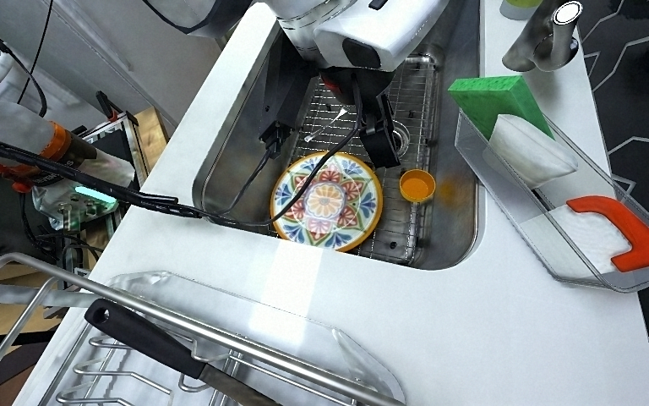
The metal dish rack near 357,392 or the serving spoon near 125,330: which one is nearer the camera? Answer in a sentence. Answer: That's the metal dish rack.
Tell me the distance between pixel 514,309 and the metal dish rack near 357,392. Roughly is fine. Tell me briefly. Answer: About 8 in apart.
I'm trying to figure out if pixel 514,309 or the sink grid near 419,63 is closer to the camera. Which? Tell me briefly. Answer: Pixel 514,309.
